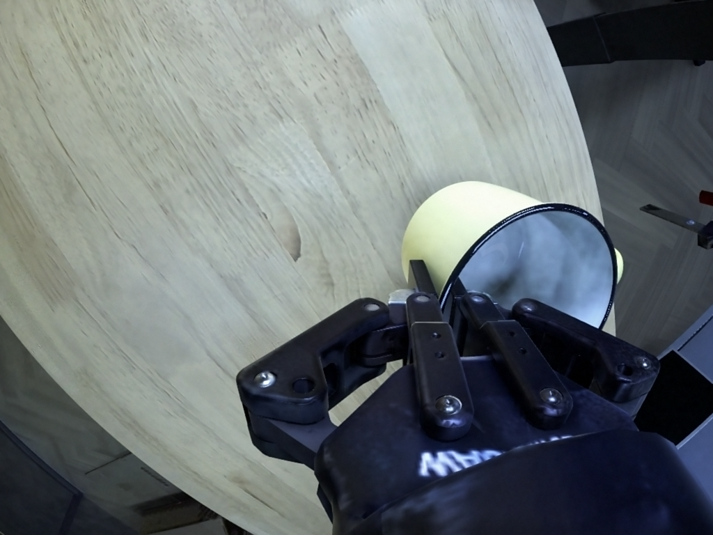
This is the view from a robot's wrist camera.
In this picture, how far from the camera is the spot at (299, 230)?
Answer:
Maybe 235 mm.
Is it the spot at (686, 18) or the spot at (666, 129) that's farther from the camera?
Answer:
My answer is the spot at (666, 129).
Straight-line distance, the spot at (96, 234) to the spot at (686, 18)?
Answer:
Roughly 649 mm.
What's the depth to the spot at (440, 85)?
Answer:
209 mm, roughly.
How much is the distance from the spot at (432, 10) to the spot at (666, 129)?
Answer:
Roughly 1420 mm in a straight line.
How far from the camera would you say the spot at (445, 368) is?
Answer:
85 mm from the camera.
